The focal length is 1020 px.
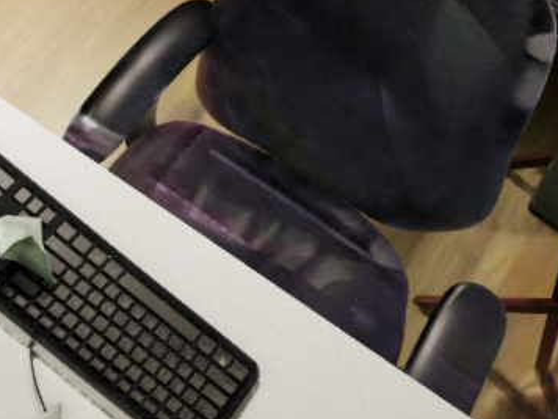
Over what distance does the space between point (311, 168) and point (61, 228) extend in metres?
0.45

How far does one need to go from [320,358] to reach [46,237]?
36.0 cm

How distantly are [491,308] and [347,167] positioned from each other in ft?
0.93

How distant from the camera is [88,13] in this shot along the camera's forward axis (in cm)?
210.6

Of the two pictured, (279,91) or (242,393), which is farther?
(279,91)

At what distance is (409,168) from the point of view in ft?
4.59

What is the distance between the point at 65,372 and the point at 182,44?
1.652ft

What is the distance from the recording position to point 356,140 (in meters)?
1.42

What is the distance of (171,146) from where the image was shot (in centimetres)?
152.6

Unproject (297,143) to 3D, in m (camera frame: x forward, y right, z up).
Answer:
(1.499, 0.027, 0.097)

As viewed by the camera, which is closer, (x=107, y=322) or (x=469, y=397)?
(x=107, y=322)

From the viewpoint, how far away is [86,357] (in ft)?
3.82

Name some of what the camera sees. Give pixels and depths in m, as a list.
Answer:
- tissue (18, 239): 1.138 m
- black keyboard (149, 333): 1.196 m

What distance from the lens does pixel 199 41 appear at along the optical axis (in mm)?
1443

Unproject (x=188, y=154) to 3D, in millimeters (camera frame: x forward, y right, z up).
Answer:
(1528, -135, 82)

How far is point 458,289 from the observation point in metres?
1.41

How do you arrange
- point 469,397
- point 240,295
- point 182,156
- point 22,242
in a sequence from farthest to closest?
point 182,156
point 469,397
point 240,295
point 22,242

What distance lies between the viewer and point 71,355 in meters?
1.17
